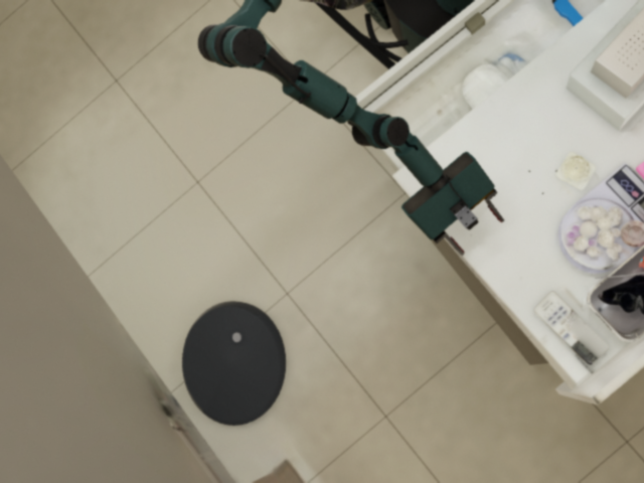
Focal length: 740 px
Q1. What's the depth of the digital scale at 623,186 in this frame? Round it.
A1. 145 cm.

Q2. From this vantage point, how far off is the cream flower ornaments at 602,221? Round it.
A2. 142 cm.

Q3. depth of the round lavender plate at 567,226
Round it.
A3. 144 cm.

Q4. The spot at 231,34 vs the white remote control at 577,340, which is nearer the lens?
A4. The spot at 231,34.

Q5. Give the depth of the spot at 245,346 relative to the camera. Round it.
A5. 228 cm.

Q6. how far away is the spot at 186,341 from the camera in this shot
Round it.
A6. 231 cm.

